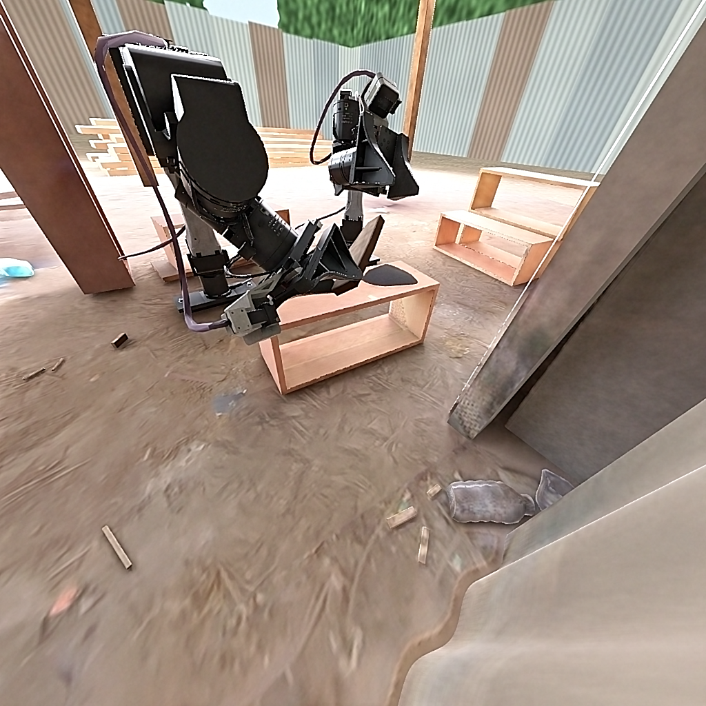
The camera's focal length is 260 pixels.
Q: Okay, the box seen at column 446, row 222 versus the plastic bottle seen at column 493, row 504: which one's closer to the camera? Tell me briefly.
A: The plastic bottle is the nearer one.
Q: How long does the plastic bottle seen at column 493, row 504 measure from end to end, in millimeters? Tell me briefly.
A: close to 107 millimetres
